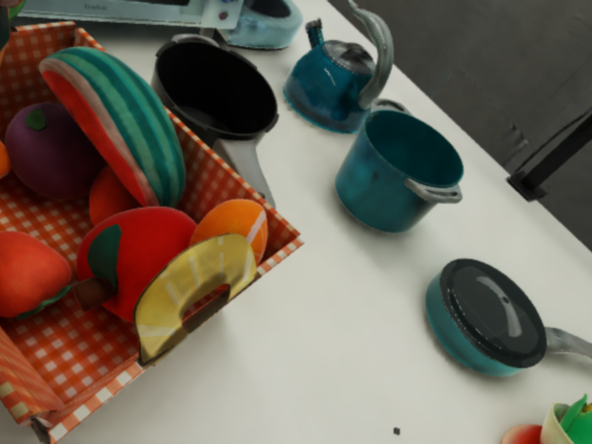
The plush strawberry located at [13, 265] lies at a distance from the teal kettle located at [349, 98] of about 41 cm.
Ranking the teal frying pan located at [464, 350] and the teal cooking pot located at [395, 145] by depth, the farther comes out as the teal cooking pot.
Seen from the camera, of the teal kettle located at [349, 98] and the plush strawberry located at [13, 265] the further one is the teal kettle.
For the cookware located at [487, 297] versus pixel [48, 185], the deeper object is the cookware located at [487, 297].
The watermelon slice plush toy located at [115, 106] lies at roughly 28 cm from the camera.
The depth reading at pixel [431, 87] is 122 cm.
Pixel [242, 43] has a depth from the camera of 61 cm.
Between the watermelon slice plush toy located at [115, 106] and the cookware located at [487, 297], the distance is 35 cm.
